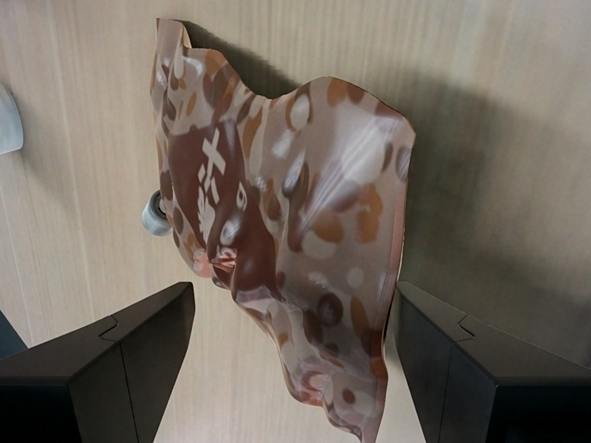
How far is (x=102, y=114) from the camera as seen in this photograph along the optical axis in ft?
1.159

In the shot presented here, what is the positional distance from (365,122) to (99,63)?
0.232 m

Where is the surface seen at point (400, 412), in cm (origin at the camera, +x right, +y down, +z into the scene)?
(4.1, 7.4, 23.4)

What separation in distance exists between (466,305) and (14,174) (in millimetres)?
454

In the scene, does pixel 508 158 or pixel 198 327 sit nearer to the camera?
pixel 508 158

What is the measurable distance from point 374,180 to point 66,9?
0.880ft

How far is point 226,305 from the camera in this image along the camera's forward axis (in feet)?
1.029

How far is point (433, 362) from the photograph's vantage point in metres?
0.134

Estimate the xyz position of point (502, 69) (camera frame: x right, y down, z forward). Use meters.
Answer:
(0.054, -0.040, 0.157)

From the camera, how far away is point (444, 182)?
0.599ft

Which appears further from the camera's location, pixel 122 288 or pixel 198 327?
pixel 122 288

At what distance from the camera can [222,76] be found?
219mm

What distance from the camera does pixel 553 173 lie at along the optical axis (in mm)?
155

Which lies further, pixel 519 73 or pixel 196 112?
pixel 196 112

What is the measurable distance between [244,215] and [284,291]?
0.035m

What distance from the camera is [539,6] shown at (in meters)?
0.145

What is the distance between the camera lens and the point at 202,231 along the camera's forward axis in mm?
237
